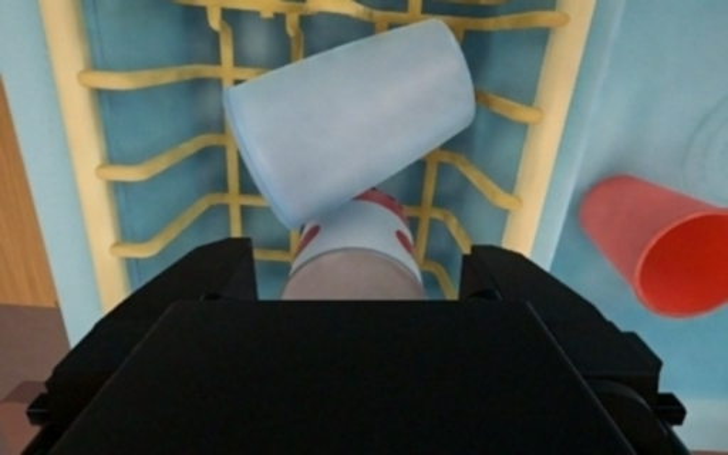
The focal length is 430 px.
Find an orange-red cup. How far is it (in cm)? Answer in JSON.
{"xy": [661, 275], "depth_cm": 16.8}
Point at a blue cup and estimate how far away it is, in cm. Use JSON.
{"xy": [313, 157], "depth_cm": 12.2}
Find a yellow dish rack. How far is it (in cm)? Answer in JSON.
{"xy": [548, 124], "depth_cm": 11.3}
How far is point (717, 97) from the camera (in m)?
0.172
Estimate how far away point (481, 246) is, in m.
0.106
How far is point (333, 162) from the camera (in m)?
0.124
